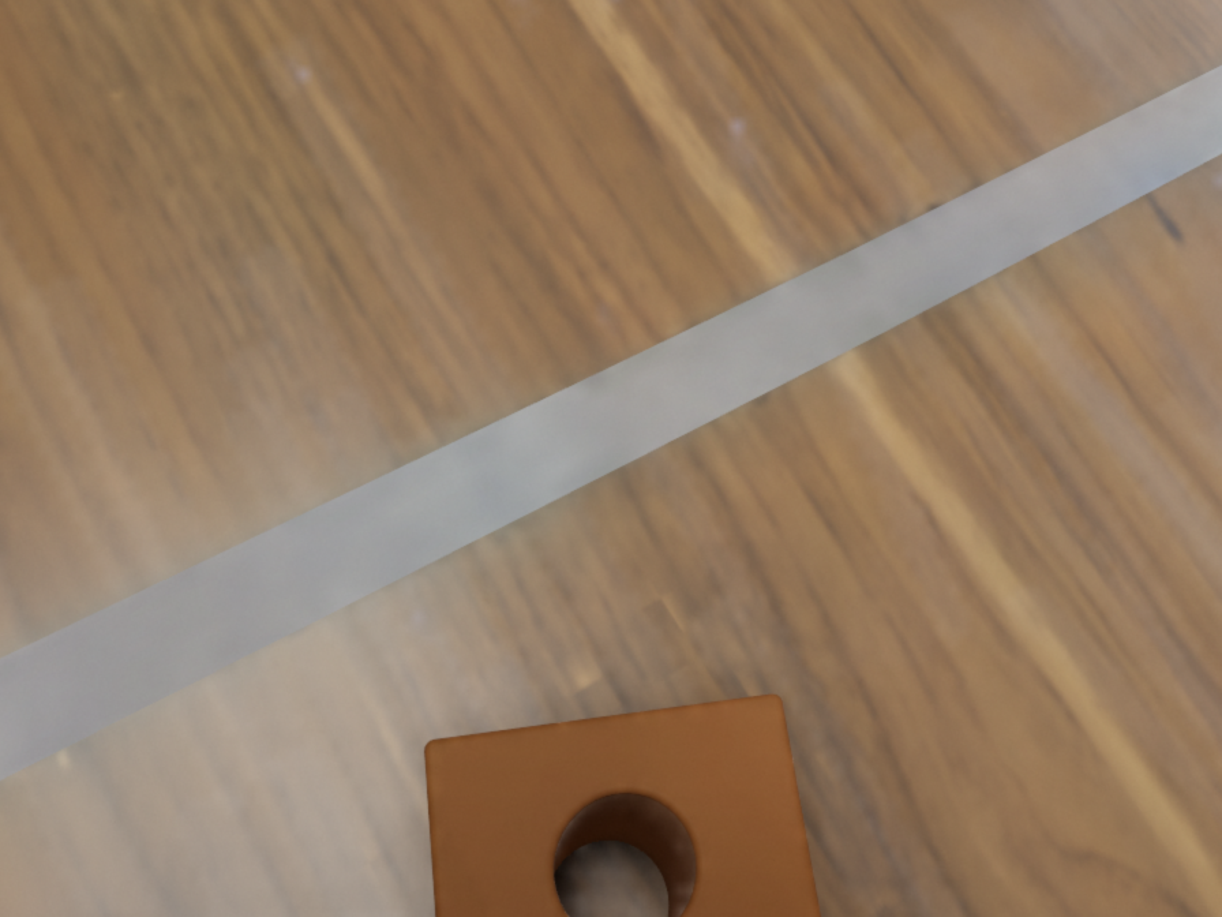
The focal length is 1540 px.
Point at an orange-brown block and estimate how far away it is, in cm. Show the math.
Pixel: (498, 841)
Edge pixels: (429, 830), (800, 804)
Apparent span = sqrt((800 - 429)^2 + (830 - 804)^2) = 372 px
Physical span ≈ 5.3 cm
Distance = focal length * physical span / apparent span = 1540 * 5.3 / 372 = 21.9 cm
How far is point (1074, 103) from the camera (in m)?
0.35
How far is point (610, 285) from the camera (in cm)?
30.9
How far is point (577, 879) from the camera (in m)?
0.25
